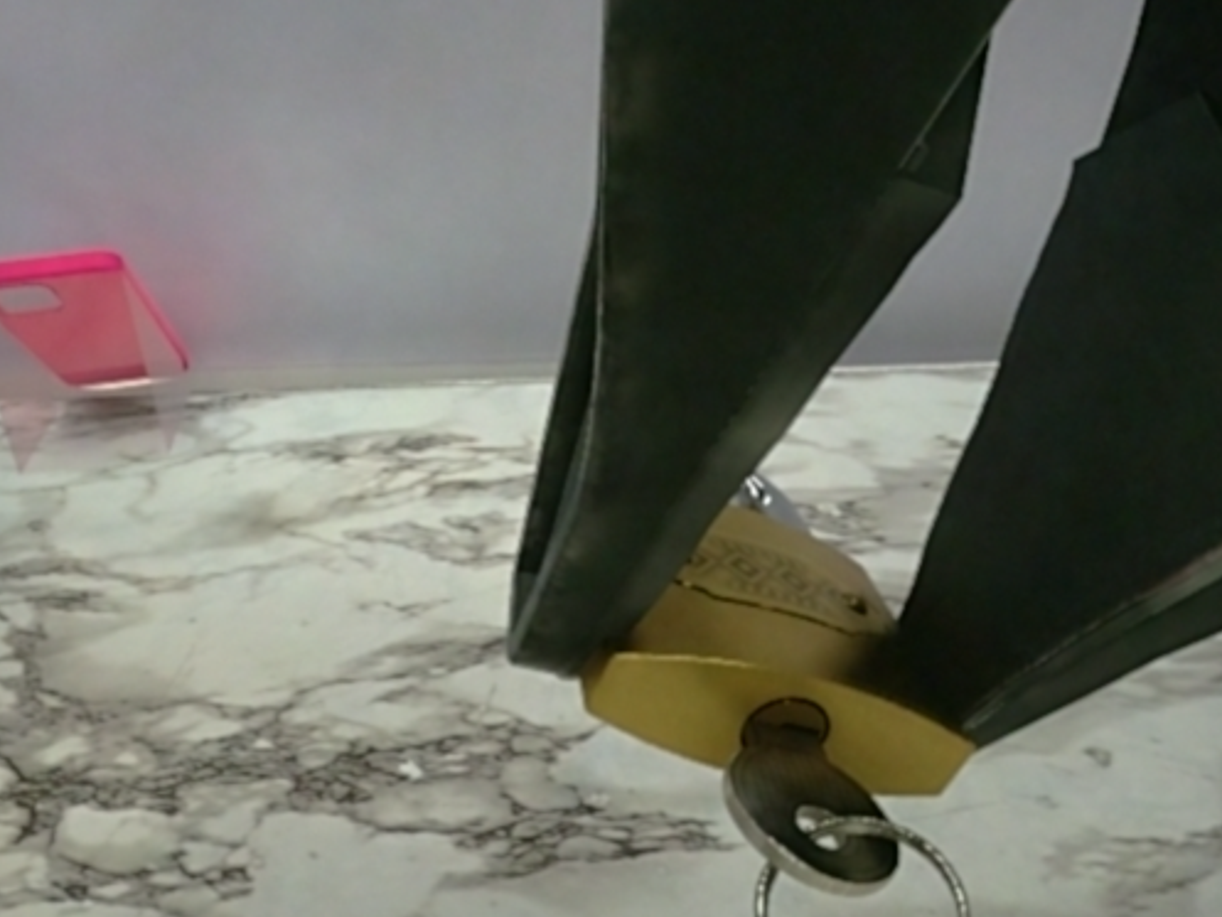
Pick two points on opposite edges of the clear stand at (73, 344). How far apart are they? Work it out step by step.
Physical size ≈ 9.4 cm
Edges: (64, 275), (90, 465)
Size in pixels = sqrt((90 - 64)^2 + (465 - 275)^2) = 192 px
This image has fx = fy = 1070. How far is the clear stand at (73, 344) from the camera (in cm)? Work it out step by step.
Distance = focal length * physical size / size in pixels = 1070 * 9.4 / 192 = 52.4 cm
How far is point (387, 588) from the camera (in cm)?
40.1
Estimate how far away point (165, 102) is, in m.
0.580
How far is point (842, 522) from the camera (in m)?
0.408
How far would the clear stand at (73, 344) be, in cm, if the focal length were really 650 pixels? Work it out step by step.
Distance = focal length * physical size / size in pixels = 650 * 9.4 / 192 = 31.8 cm
